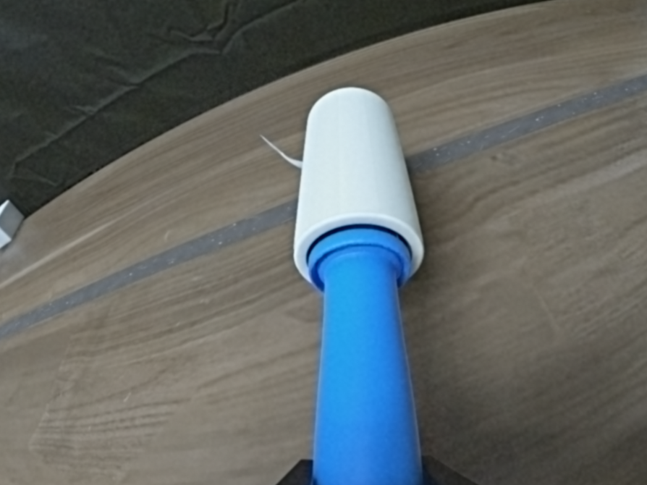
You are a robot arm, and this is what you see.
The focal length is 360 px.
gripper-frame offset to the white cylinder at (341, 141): left by 0.3 cm, up by 11.1 cm, forward by 5.4 cm
